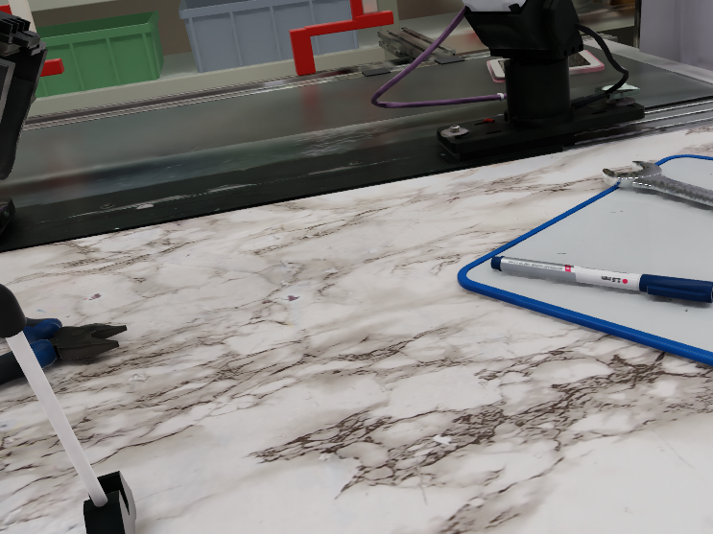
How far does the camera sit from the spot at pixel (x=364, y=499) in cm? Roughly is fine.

35 centimeters

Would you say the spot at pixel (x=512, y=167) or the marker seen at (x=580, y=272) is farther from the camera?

the spot at pixel (x=512, y=167)

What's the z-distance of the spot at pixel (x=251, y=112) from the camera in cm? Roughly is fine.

111 centimeters

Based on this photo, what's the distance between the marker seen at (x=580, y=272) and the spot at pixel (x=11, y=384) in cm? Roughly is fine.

35 centimeters

